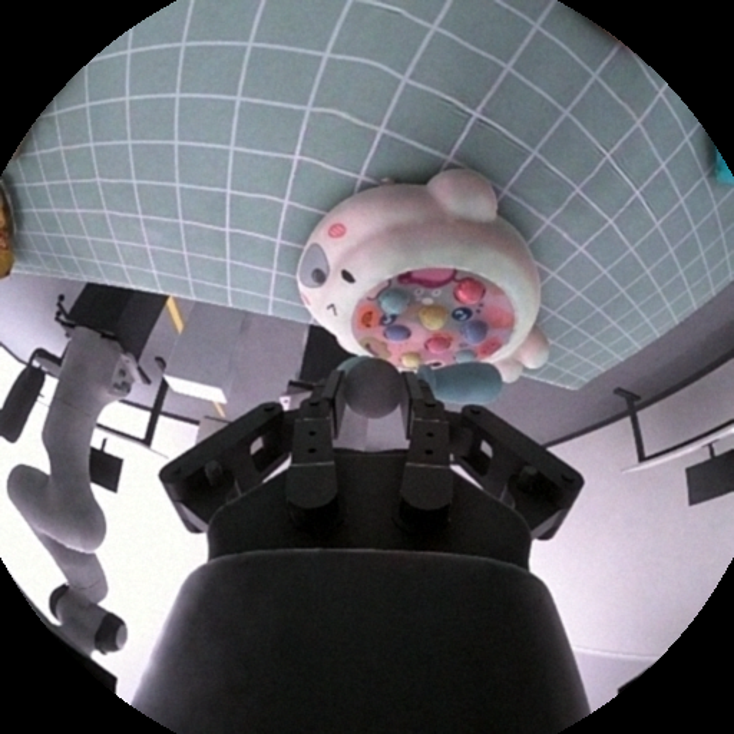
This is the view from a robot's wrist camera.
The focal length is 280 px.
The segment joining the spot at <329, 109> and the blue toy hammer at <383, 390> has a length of 6.8 inches.
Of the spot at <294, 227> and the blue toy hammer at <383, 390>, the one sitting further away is the spot at <294, 227>.
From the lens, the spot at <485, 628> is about 0.7 inches away.
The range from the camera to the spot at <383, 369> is 5.9 inches.
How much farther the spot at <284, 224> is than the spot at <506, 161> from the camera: 2.5 inches.
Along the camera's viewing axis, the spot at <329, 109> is 4.8 inches out.
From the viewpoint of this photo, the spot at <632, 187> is 4.6 inches away.
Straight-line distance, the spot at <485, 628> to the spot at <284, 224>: 9.6 inches.
